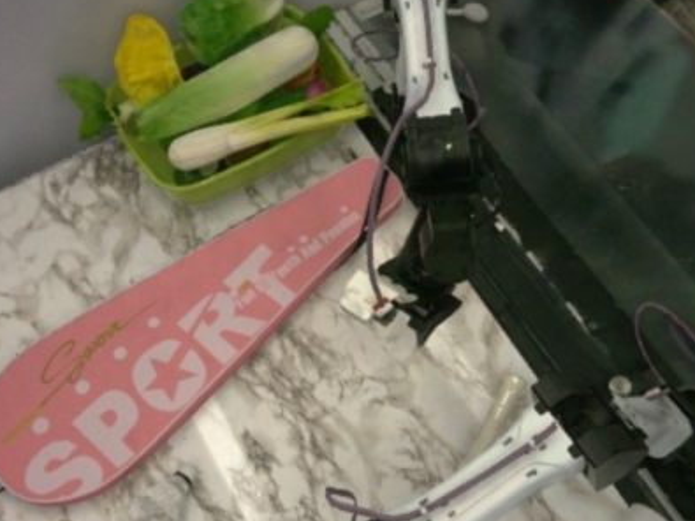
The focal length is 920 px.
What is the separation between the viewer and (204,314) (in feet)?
4.298

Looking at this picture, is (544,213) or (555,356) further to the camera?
(544,213)

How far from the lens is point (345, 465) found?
1.210 metres

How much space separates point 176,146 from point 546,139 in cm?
57.1

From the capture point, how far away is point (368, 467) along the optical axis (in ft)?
3.959

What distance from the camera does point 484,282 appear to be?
1.343 metres

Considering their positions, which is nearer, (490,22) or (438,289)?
(438,289)

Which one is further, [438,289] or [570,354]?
[570,354]

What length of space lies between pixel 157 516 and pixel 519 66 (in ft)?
2.968

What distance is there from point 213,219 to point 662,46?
31.33 inches

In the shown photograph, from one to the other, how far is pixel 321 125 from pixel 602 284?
1.551 ft

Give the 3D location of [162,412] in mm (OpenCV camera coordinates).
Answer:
(-247, 203, 1241)

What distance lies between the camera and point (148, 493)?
1159 millimetres

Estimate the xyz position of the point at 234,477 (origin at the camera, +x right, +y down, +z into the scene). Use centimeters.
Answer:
(-14.7, 28.5, 121.5)

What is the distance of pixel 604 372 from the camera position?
4.079ft

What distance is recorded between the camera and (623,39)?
153.6 centimetres

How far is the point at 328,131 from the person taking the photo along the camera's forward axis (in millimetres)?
1435

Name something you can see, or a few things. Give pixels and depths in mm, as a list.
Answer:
- celery (270, 127): 1358 mm
- pink badminton racket bag (92, 435): 1235 mm
- yellow vegetable (138, 44): 1388 mm
- green leaves (92, 106): 1428 mm
- green vegetable basket (271, 157): 1400 mm
